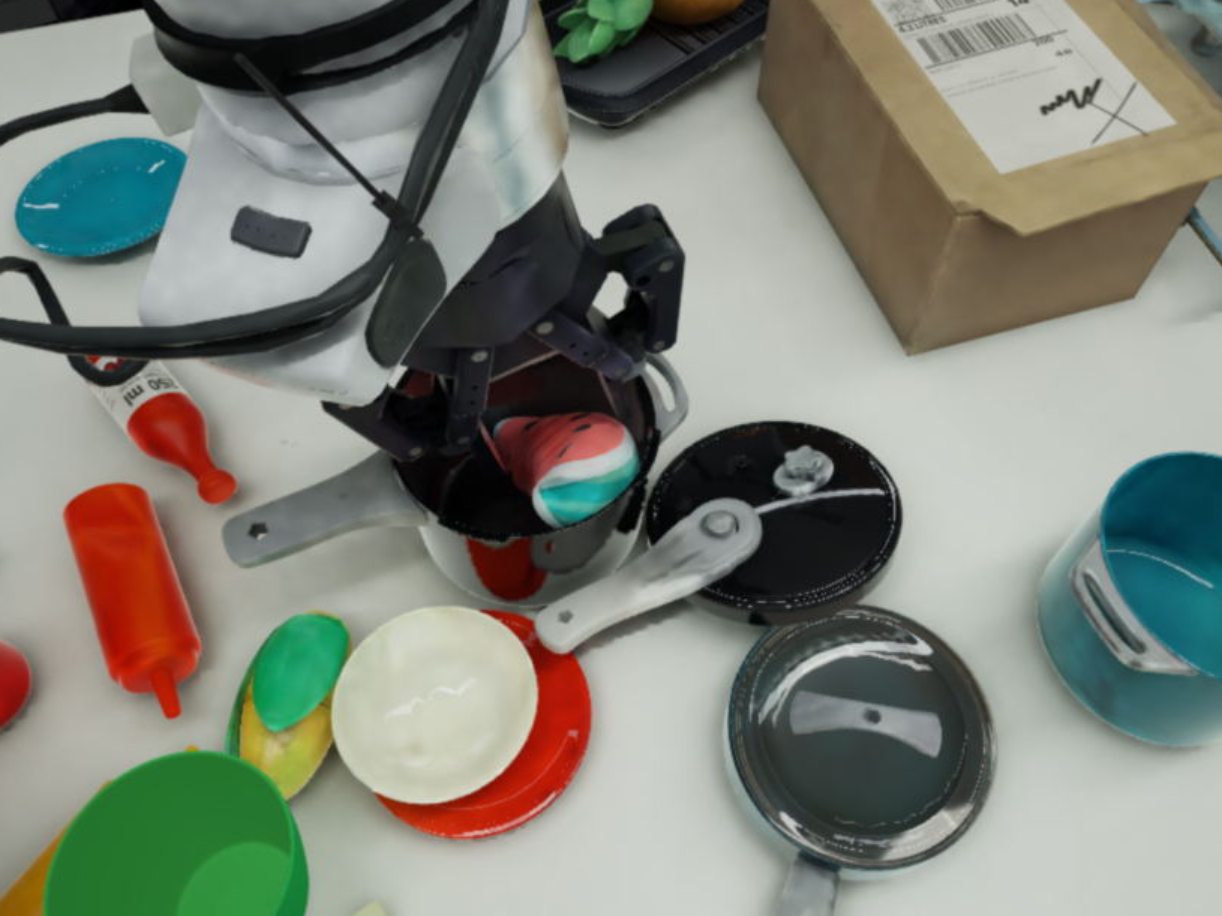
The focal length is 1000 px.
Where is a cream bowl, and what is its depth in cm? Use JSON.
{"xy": [470, 711], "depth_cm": 44.0}
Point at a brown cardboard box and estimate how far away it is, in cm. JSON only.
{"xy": [957, 215], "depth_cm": 48.3}
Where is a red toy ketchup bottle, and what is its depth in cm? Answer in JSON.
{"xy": [155, 417], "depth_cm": 47.8}
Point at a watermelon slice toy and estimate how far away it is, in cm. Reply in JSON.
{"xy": [548, 465], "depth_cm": 43.2}
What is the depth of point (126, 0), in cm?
169.9
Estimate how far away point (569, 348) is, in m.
0.374
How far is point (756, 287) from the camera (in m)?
0.596
